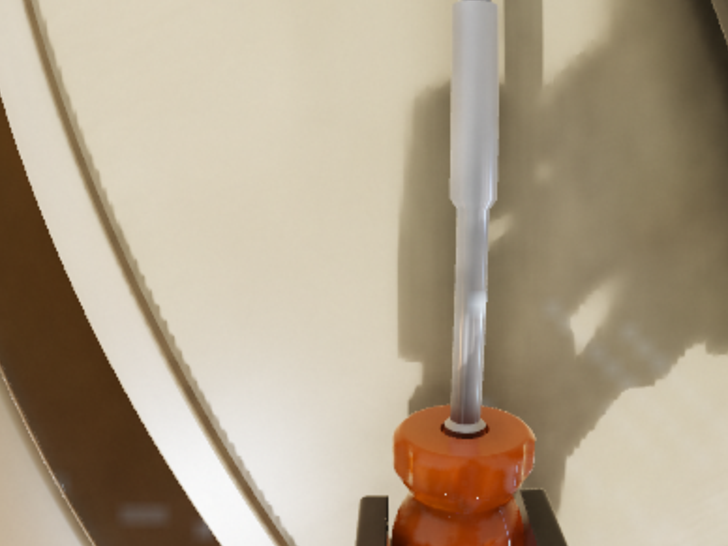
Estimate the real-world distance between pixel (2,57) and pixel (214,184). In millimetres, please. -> Approximately 81 millimeters.
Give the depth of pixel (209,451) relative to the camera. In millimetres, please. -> Approximately 152 millimeters.
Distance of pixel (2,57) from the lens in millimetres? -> Approximately 137 millimeters.
